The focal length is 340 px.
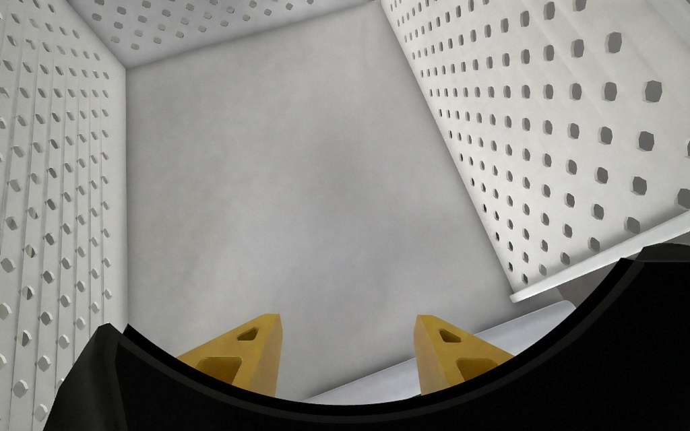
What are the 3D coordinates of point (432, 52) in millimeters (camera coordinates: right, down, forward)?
(78, -146, 300)

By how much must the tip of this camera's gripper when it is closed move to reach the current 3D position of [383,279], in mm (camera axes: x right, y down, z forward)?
(31, 16, 163)

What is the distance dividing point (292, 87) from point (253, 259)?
0.194m

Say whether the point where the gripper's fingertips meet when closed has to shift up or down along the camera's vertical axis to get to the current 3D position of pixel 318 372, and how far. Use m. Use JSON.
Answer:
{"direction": "down", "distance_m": 0.081}

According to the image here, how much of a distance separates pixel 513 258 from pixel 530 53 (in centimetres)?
14.2

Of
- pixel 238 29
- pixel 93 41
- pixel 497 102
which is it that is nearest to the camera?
pixel 497 102

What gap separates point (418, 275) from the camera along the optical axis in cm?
27.3

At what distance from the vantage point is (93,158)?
38.0 centimetres

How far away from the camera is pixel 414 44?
0.335 metres

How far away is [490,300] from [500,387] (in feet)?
0.905

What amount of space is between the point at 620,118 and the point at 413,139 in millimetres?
198

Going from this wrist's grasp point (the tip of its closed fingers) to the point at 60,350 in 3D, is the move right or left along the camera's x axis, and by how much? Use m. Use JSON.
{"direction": "left", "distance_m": 0.176}

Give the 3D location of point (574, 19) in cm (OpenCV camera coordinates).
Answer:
(10.1, -8.6, 14.7)

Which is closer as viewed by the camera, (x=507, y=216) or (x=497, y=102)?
(x=497, y=102)

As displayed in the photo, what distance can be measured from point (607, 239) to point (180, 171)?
336 millimetres

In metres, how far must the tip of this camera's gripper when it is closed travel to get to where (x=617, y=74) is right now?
0.144

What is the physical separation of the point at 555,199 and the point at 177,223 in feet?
0.968

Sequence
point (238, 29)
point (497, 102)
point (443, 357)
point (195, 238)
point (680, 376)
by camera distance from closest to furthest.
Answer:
point (680, 376) → point (443, 357) → point (497, 102) → point (195, 238) → point (238, 29)

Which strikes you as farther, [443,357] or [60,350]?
[60,350]

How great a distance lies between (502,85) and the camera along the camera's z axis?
21.1 cm

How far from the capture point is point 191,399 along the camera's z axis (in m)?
0.015

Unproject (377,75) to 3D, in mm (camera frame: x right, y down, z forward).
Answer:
(35, -153, 364)

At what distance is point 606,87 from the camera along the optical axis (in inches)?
18.70

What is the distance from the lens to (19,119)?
358 mm

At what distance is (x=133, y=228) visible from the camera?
0.305m

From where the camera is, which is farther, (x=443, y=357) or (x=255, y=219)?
(x=255, y=219)

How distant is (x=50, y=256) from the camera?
0.217 m
